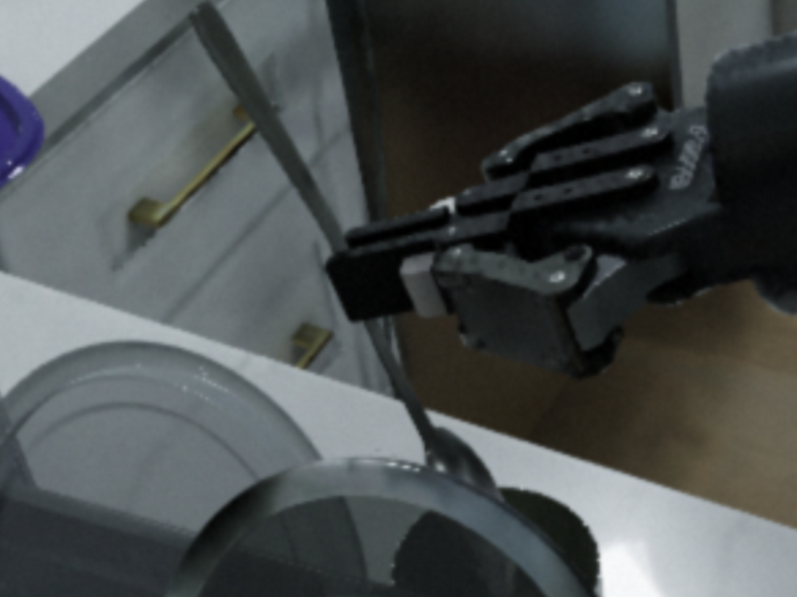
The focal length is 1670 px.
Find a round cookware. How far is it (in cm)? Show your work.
Pixel: (267, 557)
Edges: (181, 558), (569, 558)
Apparent size = 569 − 181 = 388 px
Real size ≈ 11.8 cm
Distance = focal length × real size / apparent size = 1670 × 11.8 / 388 = 50.8 cm
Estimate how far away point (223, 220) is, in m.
1.262
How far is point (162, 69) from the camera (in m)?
1.169
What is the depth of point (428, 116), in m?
1.496
